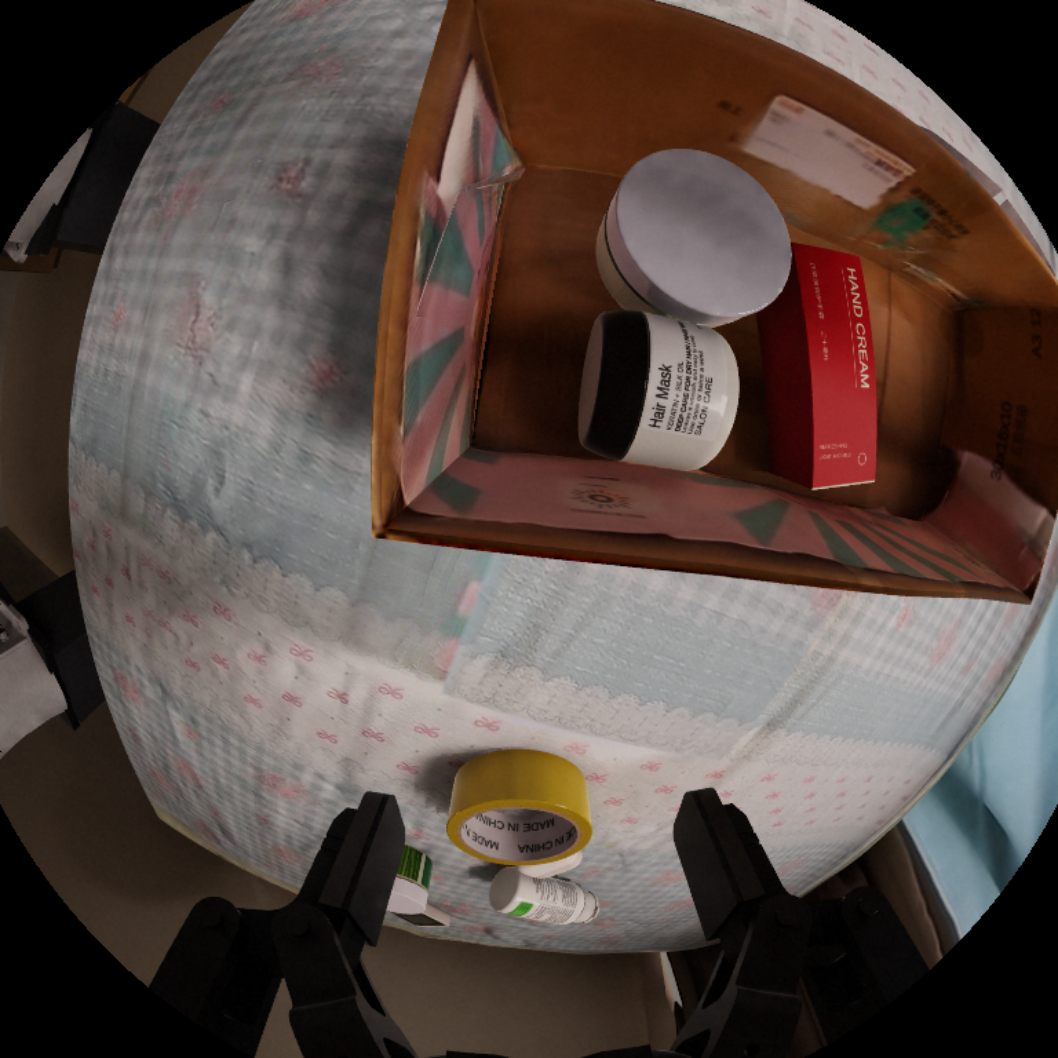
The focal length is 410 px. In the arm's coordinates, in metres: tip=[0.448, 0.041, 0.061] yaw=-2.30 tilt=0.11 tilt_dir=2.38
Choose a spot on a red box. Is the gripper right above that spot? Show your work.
Red box: pixel (806, 361)
Where the gripper would land: (535, 605)
Gap right in the image ≈ 0.102 m
Gap up in the image ≈ 0.122 m
Image right, in the arm's axes = (cos(yaw), sin(yaw)) = (cos(-2.30), sin(-2.30)) = (-0.666, -0.746)
Image up, in the arm's axes = (-sin(yaw), cos(yaw)) = (0.746, -0.666)
Move = gap right · image right + gap up · image up = 0.102 · (-0.666, -0.746) + 0.122 · (0.746, -0.666) = (0.023, -0.157) m
Target = tip + move = (0.448, 0.041) + (0.023, -0.157) = (0.471, -0.116) m
Distance to move = √(0.023² + (-0.157)²) = 0.159 m
Lined up (within 0.02 m)? 0.159 ≥ 0.02, so no
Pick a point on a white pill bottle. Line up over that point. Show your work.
White pill bottle: pixel (522, 894)
Where the gripper would land: (535, 605)
Gap right in the image ≈ -0.009 m
Gap up in the image ≈ -0.279 m
Image right, in the arm's axes = (cos(yaw), sin(yaw)) = (cos(-2.30), sin(-2.30)) = (-0.666, -0.746)
Image up, in the arm's axes = (-sin(yaw), cos(yaw)) = (0.746, -0.666)
Move = gap right · image right + gap up · image up = -0.009 · (-0.666, -0.746) + (-0.279) · (0.746, -0.666) = (-0.202, 0.193) m
Target = tip + move = (0.448, 0.041) + (-0.202, 0.193) = (0.246, 0.234) m
Distance to move = √((-0.202)² + 0.193²) = 0.279 m
Already lined up (within 0.02 m)? 0.279 ≥ 0.02, so no
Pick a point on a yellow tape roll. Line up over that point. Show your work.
Yellow tape roll: pixel (478, 821)
Where the gripper would land: (535, 605)
Gap right in the image ≈ -0.040 m
Gap up in the image ≈ -0.173 m
Image right, in the arm's axes = (cos(yaw), sin(yaw)) = (cos(-2.30), sin(-2.30)) = (-0.666, -0.746)
Image up, in the arm's axes = (-sin(yaw), cos(yaw)) = (0.746, -0.666)
Move = gap right · image right + gap up · image up = -0.040 · (-0.666, -0.746) + (-0.173) · (0.746, -0.666) = (-0.102, 0.145) m
Target = tip + move = (0.448, 0.041) + (-0.102, 0.145) = (0.346, 0.186) m
Distance to move = √((-0.102)² + 0.145²) = 0.177 m
Already lined up (within 0.02 m)? 0.177 ≥ 0.02, so no
